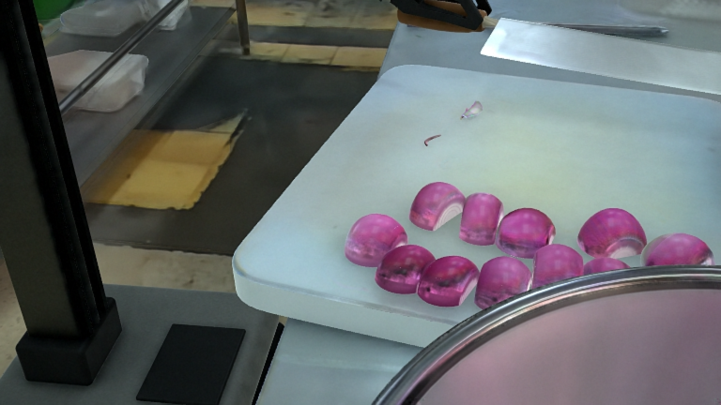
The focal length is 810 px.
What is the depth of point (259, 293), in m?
0.566
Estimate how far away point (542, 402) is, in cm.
39.2
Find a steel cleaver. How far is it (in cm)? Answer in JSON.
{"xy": [619, 52], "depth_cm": 75.3}
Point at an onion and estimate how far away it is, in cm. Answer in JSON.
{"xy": [625, 230], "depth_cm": 56.7}
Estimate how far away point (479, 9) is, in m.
0.805
